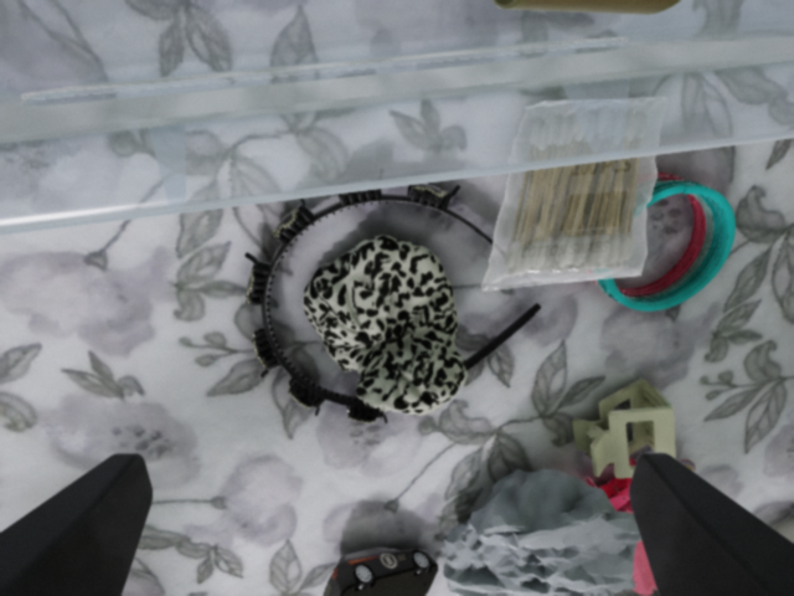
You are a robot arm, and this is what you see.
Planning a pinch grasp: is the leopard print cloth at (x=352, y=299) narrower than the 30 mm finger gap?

Nope.

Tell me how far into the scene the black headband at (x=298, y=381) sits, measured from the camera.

259 mm.

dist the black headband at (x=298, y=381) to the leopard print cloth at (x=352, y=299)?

56 mm.

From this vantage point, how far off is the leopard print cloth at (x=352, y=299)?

234 mm.

